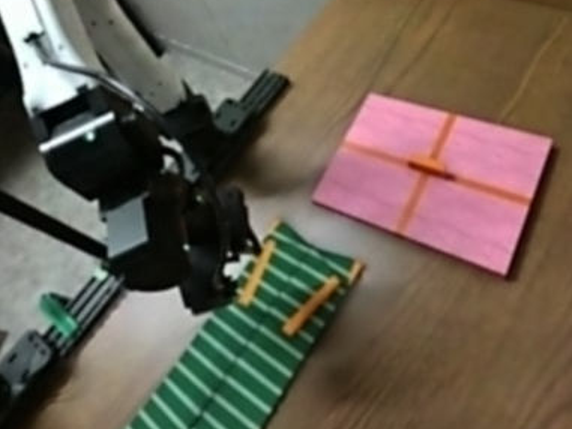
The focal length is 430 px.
How wide is the lid at pixel <464, 215>?
Options: 30cm | 52cm
30cm
